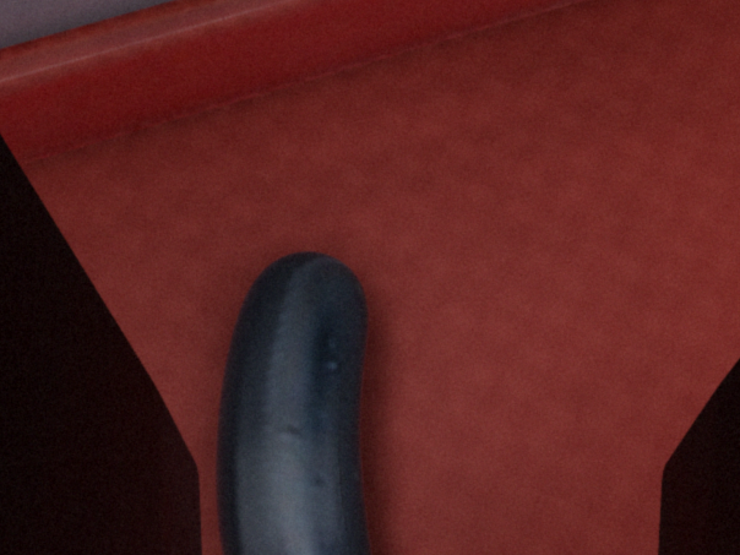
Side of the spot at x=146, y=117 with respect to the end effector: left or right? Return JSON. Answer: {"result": "left"}
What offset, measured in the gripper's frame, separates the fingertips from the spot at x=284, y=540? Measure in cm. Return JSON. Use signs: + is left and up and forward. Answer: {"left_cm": 2.0, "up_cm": -2.4, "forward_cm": 4.5}
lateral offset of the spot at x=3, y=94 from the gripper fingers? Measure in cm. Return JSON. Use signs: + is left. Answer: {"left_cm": 8.2}
